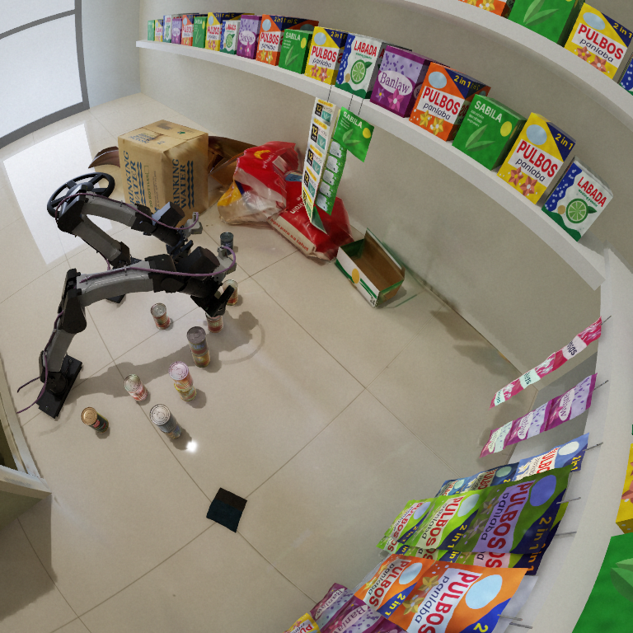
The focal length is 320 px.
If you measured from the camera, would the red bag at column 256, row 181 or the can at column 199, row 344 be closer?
can
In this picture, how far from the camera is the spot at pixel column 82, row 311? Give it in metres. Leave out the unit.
0.565
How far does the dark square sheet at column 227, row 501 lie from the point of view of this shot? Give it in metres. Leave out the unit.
0.714
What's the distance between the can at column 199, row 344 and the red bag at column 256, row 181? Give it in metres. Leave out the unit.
0.715
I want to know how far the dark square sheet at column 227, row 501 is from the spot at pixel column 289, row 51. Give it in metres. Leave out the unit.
1.480
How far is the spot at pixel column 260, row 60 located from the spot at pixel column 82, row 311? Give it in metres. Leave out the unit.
1.150
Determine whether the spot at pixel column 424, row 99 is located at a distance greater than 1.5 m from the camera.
no
